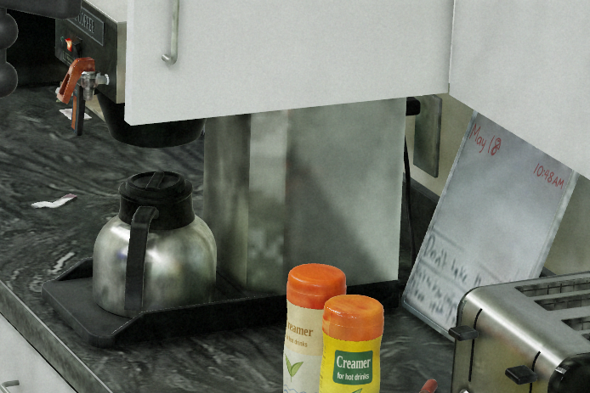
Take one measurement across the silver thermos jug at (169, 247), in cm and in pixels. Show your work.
Actual span ≈ 16.3 cm
Edges: (93, 251), (215, 246)
Span in the image = √((215 - 93)² + (251 - 246)²) = 122 px
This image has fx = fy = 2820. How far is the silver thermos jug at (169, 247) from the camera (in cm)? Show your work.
Distance = focal length · actual span / span in the image = 2820 · 16.3 / 122 = 376.8 cm
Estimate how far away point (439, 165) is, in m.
3.979
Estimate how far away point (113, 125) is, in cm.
368.8
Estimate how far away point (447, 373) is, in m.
3.646
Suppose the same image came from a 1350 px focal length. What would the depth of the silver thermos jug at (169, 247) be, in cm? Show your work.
Distance = focal length · actual span / span in the image = 1350 · 16.3 / 122 = 180.4 cm
